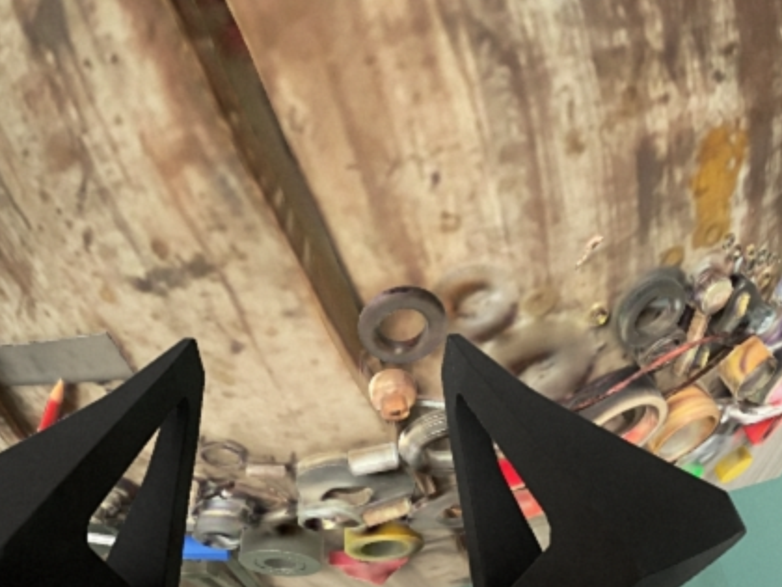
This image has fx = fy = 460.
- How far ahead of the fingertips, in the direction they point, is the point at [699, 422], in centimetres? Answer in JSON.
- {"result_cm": 2.2}
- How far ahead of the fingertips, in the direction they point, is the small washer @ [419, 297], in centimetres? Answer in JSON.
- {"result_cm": 3.2}
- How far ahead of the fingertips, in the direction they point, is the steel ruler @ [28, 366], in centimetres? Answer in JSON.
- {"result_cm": 4.1}
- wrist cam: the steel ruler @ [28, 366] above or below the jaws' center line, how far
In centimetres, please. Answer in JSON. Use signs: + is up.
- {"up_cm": -5.5}
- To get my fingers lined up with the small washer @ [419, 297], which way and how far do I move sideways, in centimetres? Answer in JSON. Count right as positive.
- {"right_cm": 3.0}
